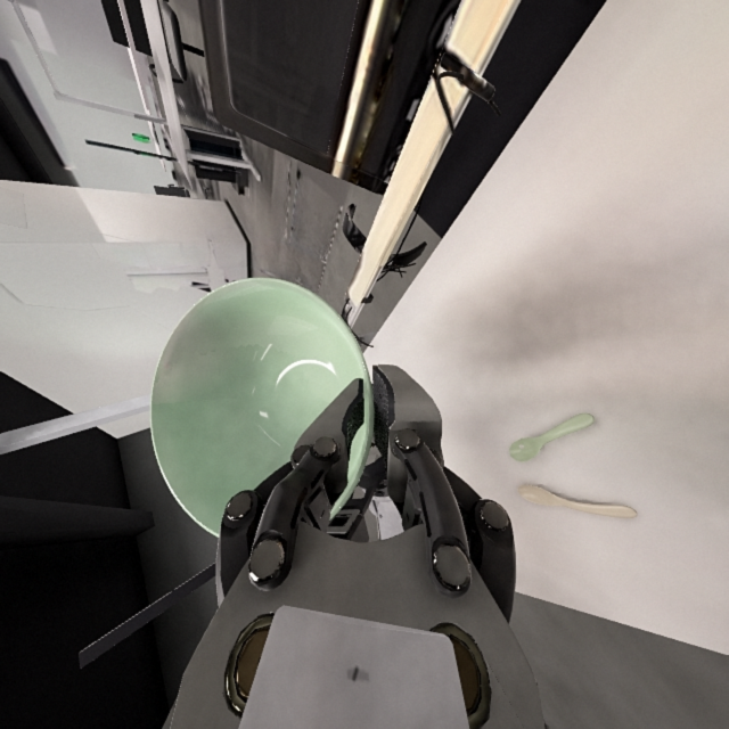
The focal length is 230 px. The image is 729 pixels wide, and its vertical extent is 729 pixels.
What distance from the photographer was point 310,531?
6.4 centimetres

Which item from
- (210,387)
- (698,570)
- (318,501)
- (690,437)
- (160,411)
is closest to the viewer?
(318,501)

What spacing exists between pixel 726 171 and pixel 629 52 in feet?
0.51

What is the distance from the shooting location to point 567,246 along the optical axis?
315 millimetres

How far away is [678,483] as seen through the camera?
0.30 m

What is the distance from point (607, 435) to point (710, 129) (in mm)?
348

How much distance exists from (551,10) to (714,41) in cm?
45.4

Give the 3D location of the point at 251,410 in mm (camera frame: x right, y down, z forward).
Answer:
(-98, 40, 201)

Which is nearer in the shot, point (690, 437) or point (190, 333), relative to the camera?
point (190, 333)

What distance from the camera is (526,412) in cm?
41.9

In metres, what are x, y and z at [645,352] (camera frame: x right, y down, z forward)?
(0.349, -0.015, 0.288)

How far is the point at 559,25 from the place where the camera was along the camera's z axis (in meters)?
0.44

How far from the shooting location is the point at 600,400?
334 mm

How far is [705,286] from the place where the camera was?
0.24 metres

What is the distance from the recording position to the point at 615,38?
242 mm

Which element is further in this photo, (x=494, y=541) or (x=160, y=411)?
(x=160, y=411)

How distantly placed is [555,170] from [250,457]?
1.607 feet
